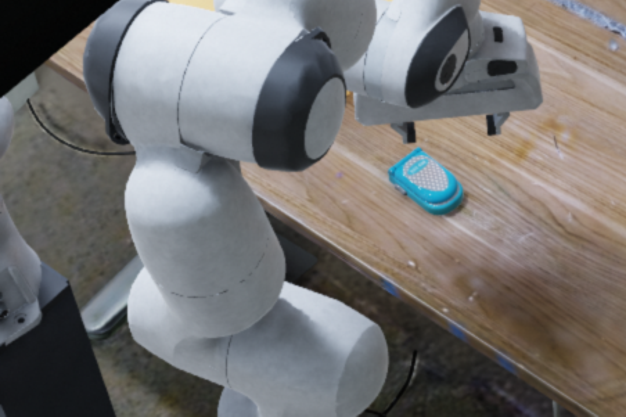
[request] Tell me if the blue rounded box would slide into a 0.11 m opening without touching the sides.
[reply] Yep.
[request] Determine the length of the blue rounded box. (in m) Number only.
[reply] 0.09
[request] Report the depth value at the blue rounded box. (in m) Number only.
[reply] 2.33
